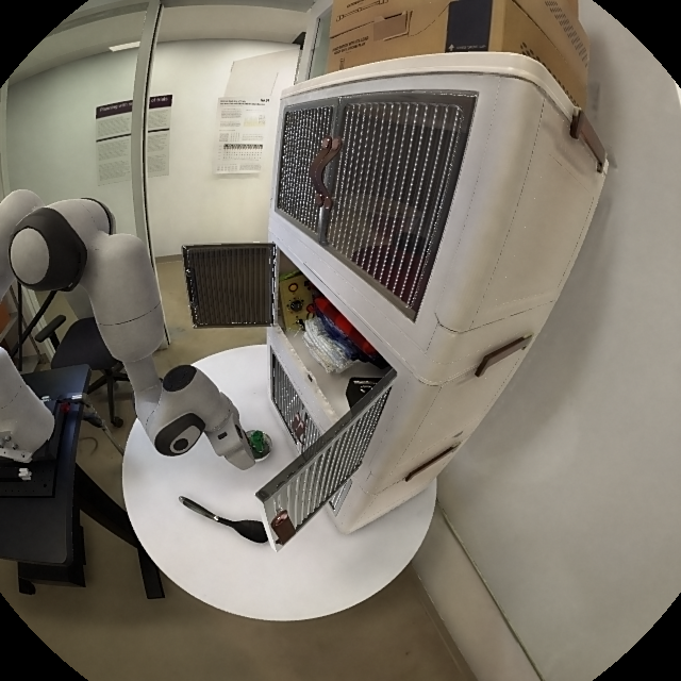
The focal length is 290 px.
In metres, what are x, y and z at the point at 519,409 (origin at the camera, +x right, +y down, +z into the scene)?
(0.390, 0.149, 0.541)

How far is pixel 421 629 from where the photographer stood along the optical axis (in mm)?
808

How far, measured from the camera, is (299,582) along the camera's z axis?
0.479 metres

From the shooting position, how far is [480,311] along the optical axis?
8.74 inches

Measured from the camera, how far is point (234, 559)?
0.494 metres

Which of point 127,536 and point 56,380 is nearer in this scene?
point 56,380

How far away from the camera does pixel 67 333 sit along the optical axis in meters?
1.218

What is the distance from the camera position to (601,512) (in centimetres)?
32.8

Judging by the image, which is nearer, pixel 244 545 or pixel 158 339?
pixel 158 339

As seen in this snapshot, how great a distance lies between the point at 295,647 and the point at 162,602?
23.57 inches

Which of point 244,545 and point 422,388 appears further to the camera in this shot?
point 244,545

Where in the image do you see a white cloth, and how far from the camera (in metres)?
(321,353), 0.605 metres

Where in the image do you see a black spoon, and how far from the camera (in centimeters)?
(250, 527), 55.2 centimeters

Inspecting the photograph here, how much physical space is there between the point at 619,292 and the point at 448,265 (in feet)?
1.267

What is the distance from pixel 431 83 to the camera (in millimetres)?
163

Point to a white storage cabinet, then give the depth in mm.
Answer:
[432,197], 213 mm

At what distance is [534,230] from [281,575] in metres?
0.735

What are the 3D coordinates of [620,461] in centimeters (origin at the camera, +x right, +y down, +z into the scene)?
(49.3, 21.2, 31.1)

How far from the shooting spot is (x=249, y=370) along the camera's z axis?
97.1 centimetres

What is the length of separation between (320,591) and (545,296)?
0.693 m
